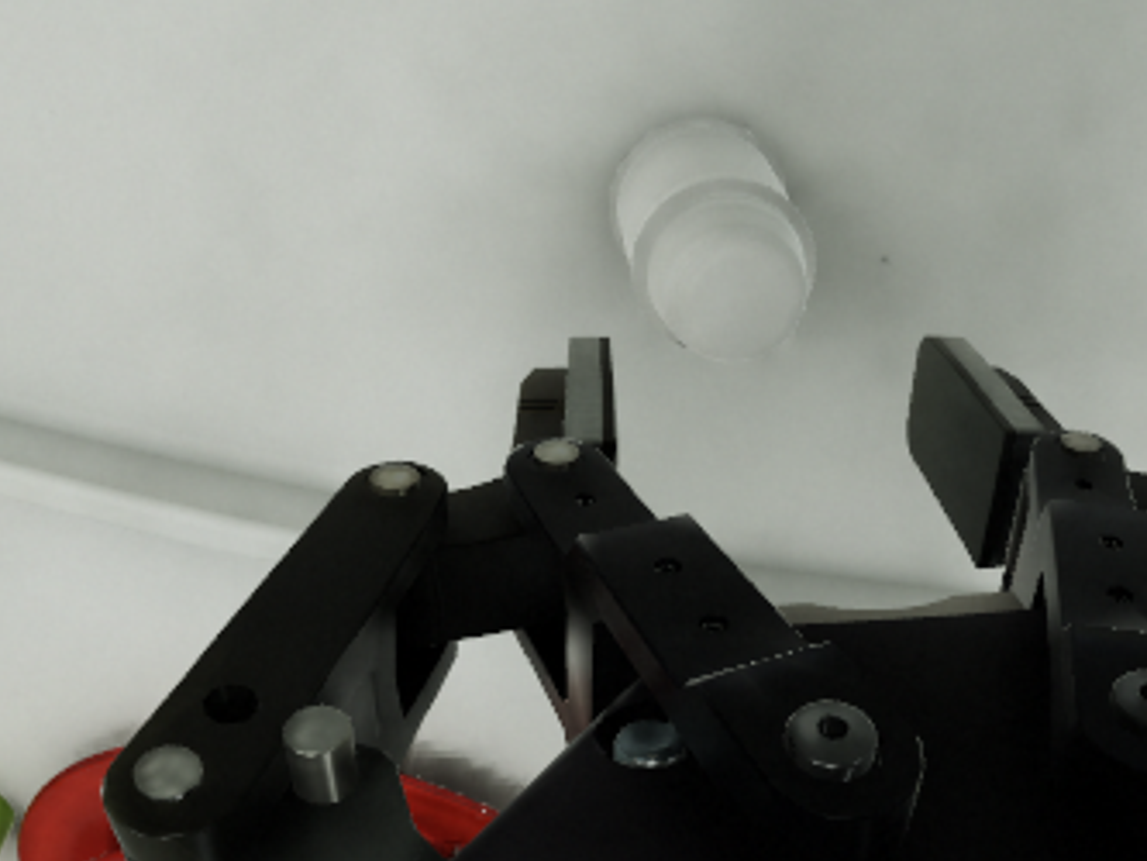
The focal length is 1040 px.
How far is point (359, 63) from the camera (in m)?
0.250
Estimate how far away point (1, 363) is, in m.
0.277
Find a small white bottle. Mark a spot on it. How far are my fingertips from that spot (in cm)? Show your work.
Where the fingertips would meet: pixel (758, 386), depth ≈ 16.9 cm
Small white bottle: pixel (700, 198), depth ≈ 21.1 cm
Forward = object depth − fingertip depth = 21.1 − 16.9 = 4.2 cm
Right of the fingertips ≈ -0.5 cm
Down from the fingertips ≈ -3.4 cm
Straight-line distance = √(forward² + right² + down²) = √(4.2² + (-0.5)² + (-3.4)²) = 5.4 cm
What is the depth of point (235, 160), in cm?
25.8
